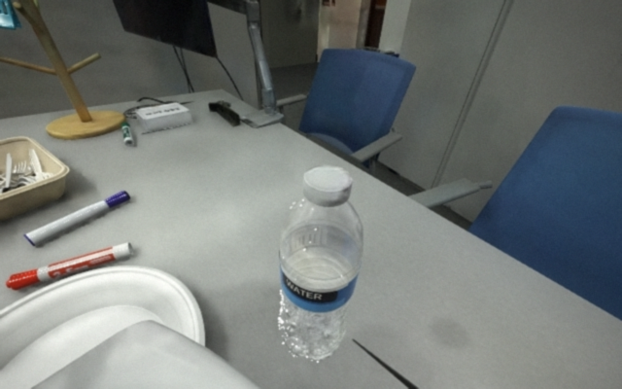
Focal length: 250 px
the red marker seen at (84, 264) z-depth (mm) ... 309
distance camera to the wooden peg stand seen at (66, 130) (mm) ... 599
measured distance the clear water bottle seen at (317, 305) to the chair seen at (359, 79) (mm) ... 1011
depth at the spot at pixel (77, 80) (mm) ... 1118
